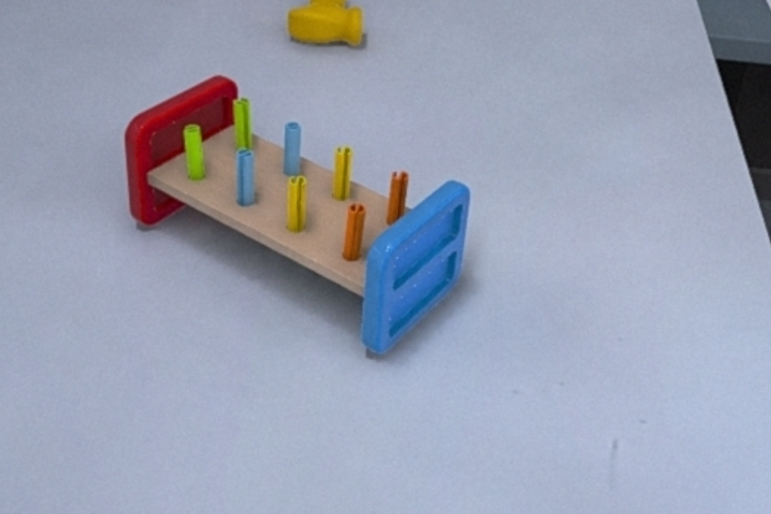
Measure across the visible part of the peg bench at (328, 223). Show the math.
Physical span ≈ 26.2 cm
Edge pixels: (129, 123), (454, 286)
Span in the image = √((454 − 129)² + (286 − 123)²) = 364 px
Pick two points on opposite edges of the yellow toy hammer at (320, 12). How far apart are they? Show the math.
Physical span ≈ 7.5 cm
Edge pixels: (289, 10), (362, 15)
Span in the image = √((362 − 289)² + (15 − 10)²) = 73 px
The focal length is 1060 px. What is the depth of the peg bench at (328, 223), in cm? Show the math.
Distance from the camera = focal length × physical span ÷ span in the image = 1060 × 26.2 ÷ 364 = 76.3 cm
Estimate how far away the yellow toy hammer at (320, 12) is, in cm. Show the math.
Distance from the camera = focal length × physical span ÷ span in the image = 1060 × 7.5 ÷ 73 = 108.9 cm
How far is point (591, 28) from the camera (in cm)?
118.7
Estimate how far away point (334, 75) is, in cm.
103.6
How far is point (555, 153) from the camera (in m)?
0.957
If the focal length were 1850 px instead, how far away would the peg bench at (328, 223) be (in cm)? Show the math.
Distance from the camera = focal length × physical span ÷ span in the image = 1850 × 26.2 ÷ 364 = 133.2 cm
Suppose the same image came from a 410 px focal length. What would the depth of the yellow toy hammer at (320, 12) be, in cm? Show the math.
Distance from the camera = focal length × physical span ÷ span in the image = 410 × 7.5 ÷ 73 = 42.1 cm
